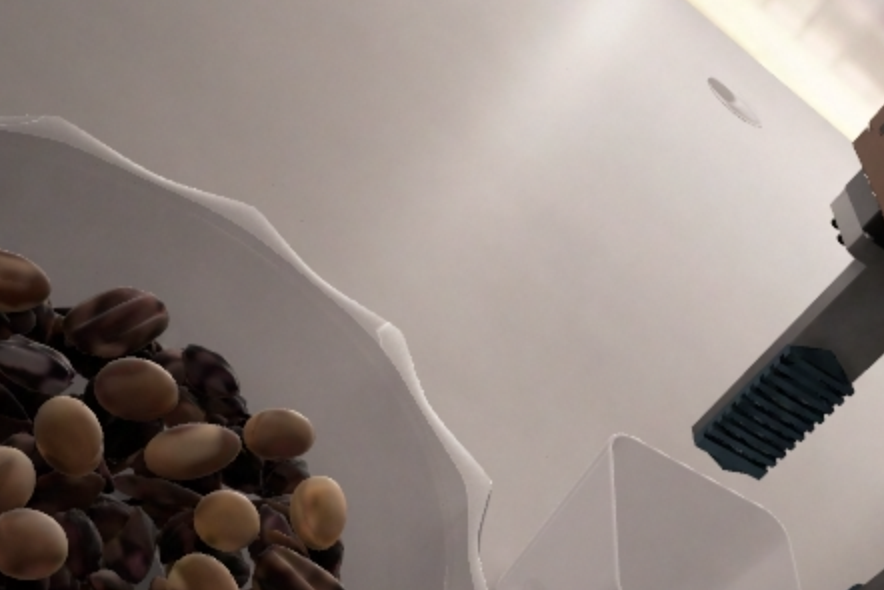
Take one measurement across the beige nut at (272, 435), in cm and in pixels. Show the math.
Real span ≈ 1.7 cm
Endpoints: (244, 435), (316, 435)
Span in pixels = 316 - 244 = 72 px
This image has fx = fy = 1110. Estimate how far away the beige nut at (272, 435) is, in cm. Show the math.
Distance = focal length · real span / span in pixels = 1110 · 1.7 / 72 = 26.2 cm
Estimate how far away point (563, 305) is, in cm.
46.1
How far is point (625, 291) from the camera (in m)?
0.506
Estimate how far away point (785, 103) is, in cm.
92.7
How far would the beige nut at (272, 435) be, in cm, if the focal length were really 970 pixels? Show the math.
Distance = focal length · real span / span in pixels = 970 · 1.7 / 72 = 22.9 cm
